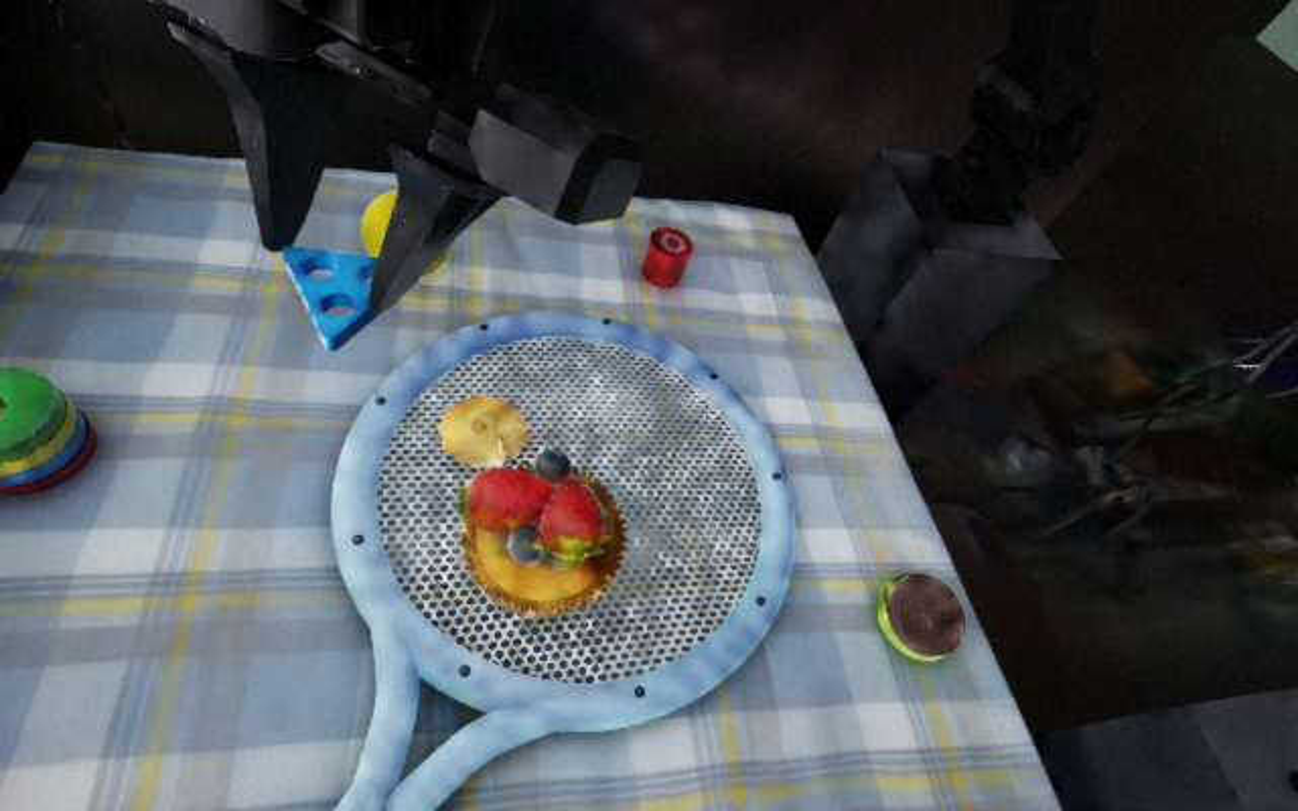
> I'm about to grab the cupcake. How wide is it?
0.068 m
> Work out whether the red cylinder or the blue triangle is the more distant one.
the red cylinder
